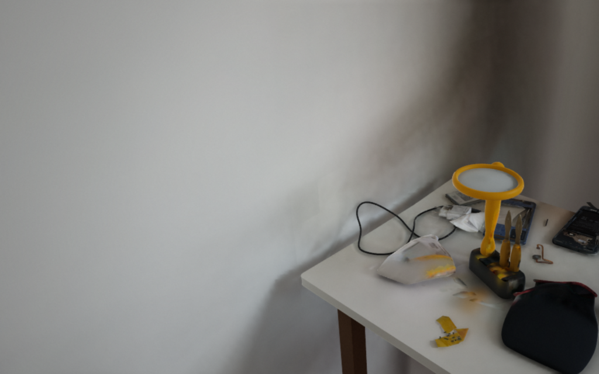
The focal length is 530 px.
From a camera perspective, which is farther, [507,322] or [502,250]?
[502,250]

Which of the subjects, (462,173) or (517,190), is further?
(462,173)

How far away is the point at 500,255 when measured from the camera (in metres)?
0.852

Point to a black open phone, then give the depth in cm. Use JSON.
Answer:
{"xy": [583, 243], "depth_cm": 93.9}

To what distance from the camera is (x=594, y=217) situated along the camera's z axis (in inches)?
39.68

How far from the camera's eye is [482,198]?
73.9cm

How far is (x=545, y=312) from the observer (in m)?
0.767

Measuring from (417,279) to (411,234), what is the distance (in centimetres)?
14.8

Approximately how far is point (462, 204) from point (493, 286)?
0.913 feet

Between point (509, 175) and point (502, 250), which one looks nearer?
point (509, 175)

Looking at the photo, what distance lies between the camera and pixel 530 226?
3.300 feet

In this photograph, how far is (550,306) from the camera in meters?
0.774

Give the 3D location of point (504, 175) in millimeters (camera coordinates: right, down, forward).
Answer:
(305, -18, 790)

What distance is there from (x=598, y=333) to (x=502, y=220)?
13.00 inches

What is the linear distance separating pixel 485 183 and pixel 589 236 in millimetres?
331

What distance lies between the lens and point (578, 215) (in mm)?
1028

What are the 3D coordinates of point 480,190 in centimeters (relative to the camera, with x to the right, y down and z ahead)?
(25.6, 0.5, 75.0)

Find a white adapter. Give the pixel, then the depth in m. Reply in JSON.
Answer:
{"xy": [457, 210], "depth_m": 1.050}

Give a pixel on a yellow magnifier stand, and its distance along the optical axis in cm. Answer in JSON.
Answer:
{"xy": [497, 176], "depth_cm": 78.3}

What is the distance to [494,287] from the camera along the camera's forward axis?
85.0 centimetres
